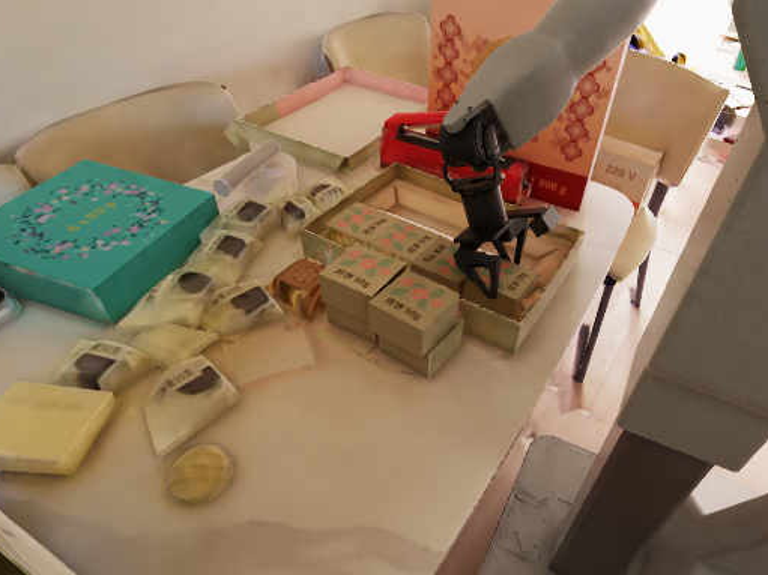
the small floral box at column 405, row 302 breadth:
10.5 cm
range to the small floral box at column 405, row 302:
69.2 cm
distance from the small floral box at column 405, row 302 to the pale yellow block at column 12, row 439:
46.4 cm
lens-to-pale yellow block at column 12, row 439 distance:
58.6 cm
